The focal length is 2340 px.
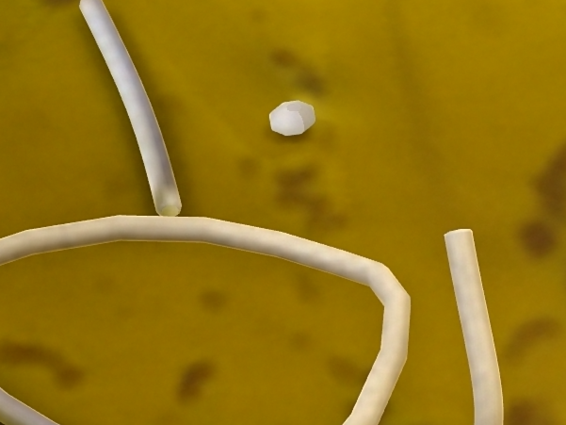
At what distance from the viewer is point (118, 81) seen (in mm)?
337

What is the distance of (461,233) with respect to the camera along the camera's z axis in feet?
0.798

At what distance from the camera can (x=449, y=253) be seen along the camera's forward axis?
0.799ft

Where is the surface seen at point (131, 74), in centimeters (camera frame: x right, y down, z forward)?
(-2.2, -2.0, 33.7)

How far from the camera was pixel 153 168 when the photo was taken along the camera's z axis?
12.70 inches

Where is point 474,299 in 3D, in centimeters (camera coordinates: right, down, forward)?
(2.0, 0.9, 24.1)

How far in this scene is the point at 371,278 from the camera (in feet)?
0.856

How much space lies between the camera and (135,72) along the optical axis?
0.338 metres

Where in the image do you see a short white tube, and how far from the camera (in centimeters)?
[134,102], 33.2 centimeters

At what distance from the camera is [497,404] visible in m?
0.239

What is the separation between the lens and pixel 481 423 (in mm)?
239
